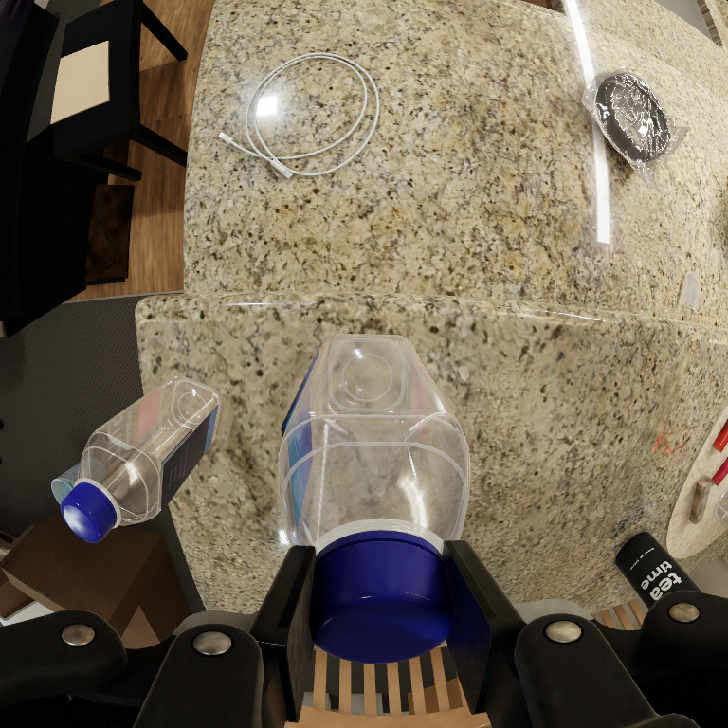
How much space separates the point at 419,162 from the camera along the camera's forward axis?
0.358 m

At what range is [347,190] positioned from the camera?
0.366 meters

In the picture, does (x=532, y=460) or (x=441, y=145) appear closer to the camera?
(x=532, y=460)

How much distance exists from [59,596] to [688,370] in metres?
2.117

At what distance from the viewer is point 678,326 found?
296 mm

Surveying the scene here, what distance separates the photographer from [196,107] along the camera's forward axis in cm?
32.8

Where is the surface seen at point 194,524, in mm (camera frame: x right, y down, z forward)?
(-194, 184, 345)

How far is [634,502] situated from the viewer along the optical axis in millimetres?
358

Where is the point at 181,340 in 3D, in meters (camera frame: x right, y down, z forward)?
(-0.165, -0.021, 0.290)

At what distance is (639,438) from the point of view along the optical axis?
0.331 meters

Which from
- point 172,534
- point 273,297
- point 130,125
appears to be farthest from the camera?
point 172,534

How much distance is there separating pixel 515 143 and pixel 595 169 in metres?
0.127

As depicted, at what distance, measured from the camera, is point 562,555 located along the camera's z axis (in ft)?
1.227

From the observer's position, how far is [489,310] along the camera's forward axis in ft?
0.950

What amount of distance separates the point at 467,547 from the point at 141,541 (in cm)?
195.5

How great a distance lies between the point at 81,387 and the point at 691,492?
80.28 inches

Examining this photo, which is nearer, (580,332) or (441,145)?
(580,332)
